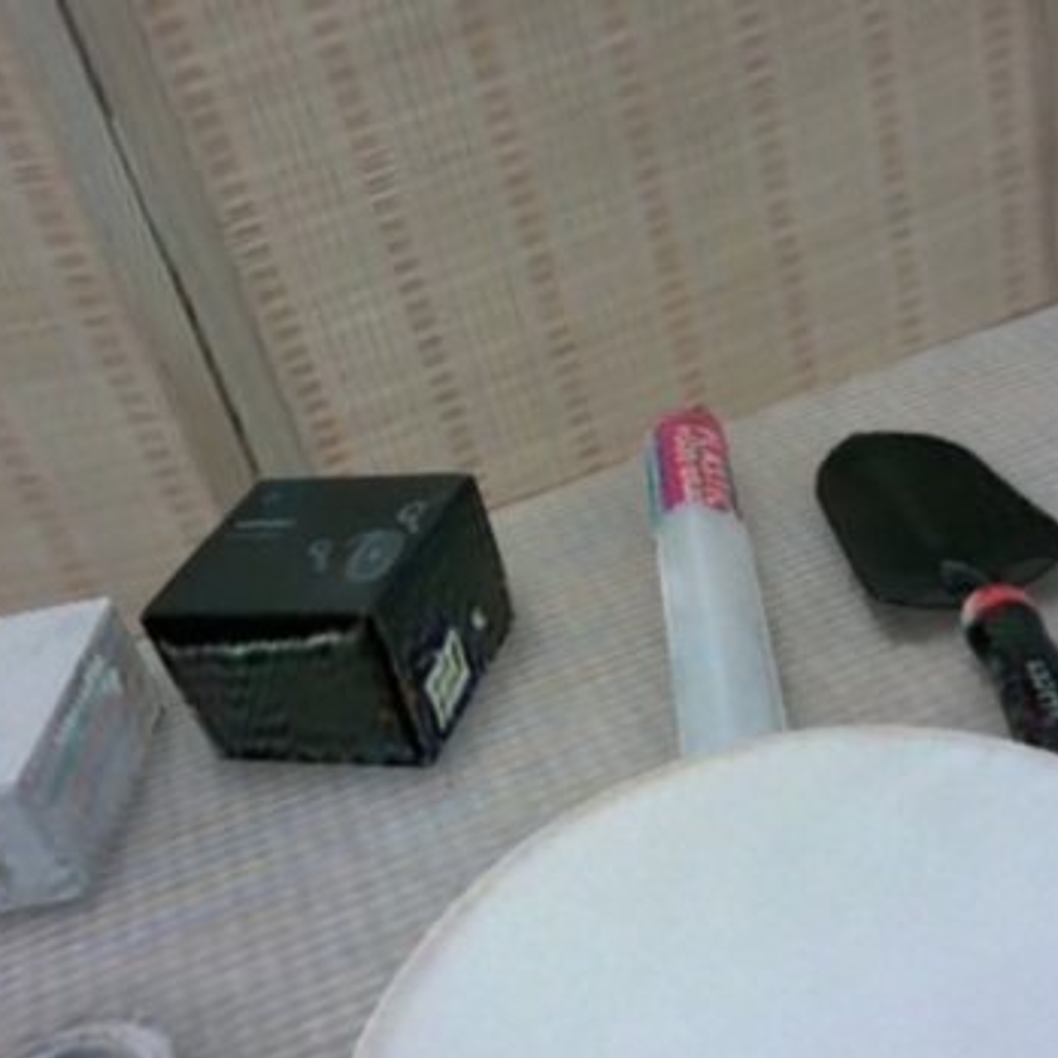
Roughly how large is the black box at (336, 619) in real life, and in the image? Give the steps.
True size ≈ 16.1 cm
Edge pixels: (139, 619), (514, 619)
Size in pixels = 514 - 139 = 375 px
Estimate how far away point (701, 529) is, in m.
0.613
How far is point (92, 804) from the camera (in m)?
0.584
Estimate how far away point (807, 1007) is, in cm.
28.7
